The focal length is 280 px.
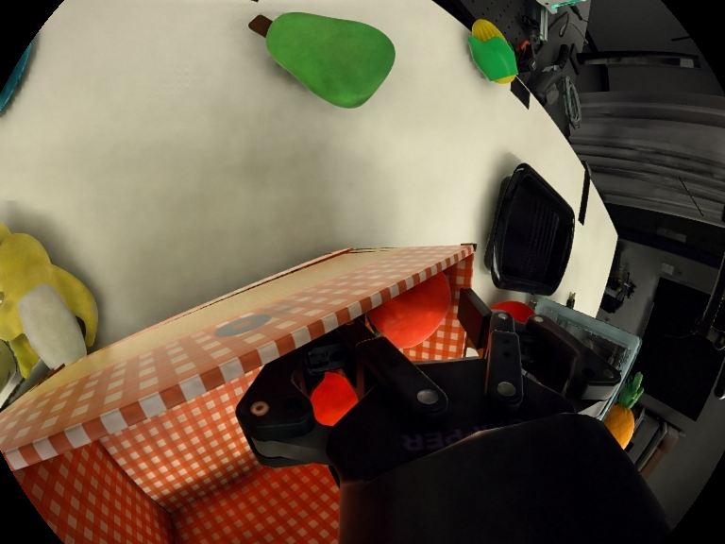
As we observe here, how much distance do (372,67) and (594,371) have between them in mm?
181

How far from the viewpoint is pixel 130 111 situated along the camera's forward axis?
0.384 feet

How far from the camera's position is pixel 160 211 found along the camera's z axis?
0.149m

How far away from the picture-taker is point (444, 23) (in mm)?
200

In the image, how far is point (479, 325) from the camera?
0.134m

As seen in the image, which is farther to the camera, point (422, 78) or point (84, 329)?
point (422, 78)

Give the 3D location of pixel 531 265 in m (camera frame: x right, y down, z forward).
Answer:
(0.262, -0.009, 0.375)

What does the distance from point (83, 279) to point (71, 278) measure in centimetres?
1.6

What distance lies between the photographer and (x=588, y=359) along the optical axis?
8.1 cm

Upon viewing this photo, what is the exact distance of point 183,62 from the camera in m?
0.123

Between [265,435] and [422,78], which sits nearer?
[265,435]

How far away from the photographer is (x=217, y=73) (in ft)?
0.453

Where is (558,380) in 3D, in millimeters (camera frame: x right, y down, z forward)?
(90, 50, 99)

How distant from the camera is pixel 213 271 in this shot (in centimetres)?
17.8

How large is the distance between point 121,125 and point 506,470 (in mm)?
239

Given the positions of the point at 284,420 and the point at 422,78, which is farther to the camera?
the point at 422,78

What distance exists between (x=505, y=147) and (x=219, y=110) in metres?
0.306
